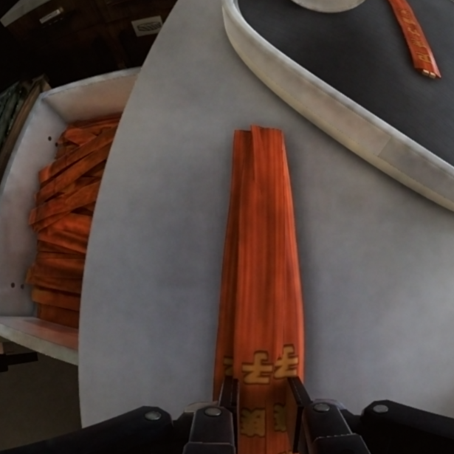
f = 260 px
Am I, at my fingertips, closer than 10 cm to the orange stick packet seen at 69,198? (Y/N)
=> N.
